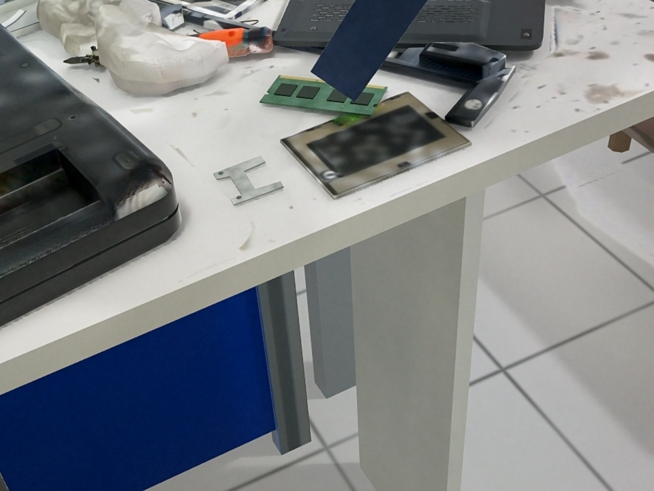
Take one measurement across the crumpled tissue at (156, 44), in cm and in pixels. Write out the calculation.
Real span ≈ 6.1 cm
Endpoints: (98, 52), (204, 39)
Span in pixels = √((204 - 98)² + (52 - 39)²) = 107 px
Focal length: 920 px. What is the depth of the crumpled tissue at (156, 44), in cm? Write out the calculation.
Depth = focal length × real span / span in pixels = 920 × 6.1 / 107 = 52.4 cm
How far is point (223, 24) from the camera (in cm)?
58.0
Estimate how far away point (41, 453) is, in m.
1.089
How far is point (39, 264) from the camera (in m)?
0.404
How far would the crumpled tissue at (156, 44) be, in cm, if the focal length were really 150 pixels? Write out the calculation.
Depth = focal length × real span / span in pixels = 150 × 6.1 / 107 = 8.6 cm
